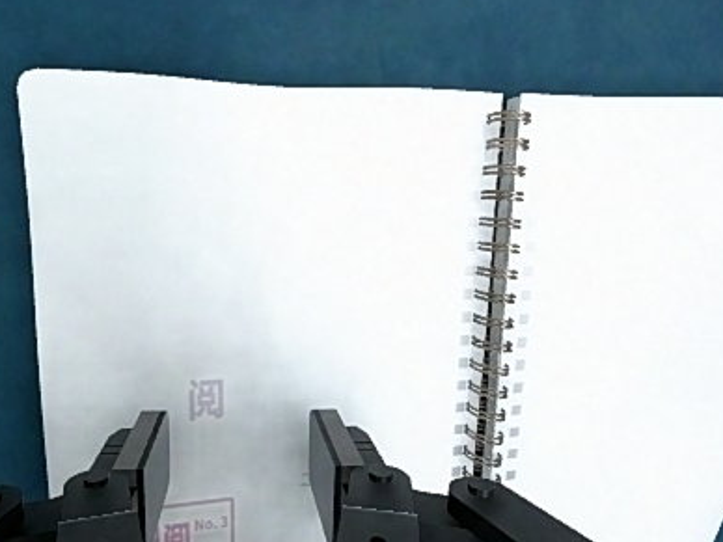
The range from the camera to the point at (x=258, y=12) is 6.8 inches.
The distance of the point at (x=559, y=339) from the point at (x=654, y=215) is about 2.2 inches.
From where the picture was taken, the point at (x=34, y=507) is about 3.9 inches away.
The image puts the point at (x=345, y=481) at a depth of 4.7 inches.
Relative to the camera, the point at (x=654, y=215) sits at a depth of 8.8 inches.
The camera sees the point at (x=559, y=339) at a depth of 8.5 inches.
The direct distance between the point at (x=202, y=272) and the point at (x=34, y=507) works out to 3.4 inches.
